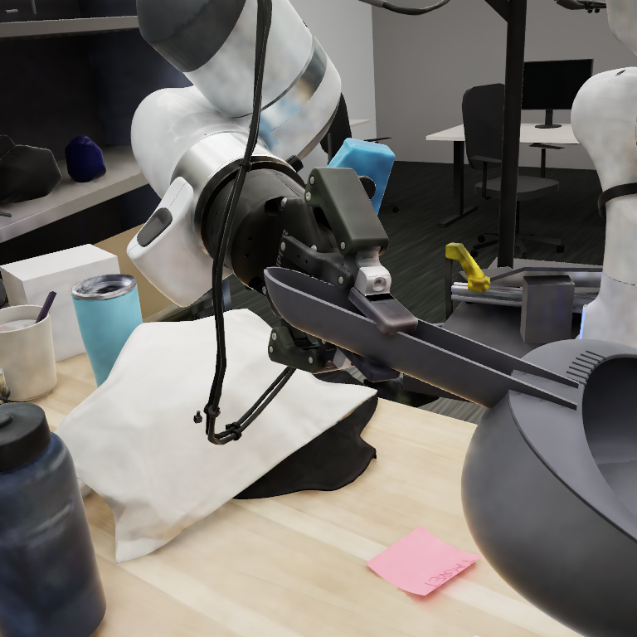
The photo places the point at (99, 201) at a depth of 64 inches.
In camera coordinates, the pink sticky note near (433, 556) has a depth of 26 inches.
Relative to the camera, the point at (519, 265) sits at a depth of 54 inches.
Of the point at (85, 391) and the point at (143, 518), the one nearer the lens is the point at (143, 518).
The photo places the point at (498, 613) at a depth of 23 inches.
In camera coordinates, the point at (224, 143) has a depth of 19 inches.
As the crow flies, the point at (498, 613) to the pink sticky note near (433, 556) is 3 inches.
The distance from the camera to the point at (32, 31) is 56 inches.
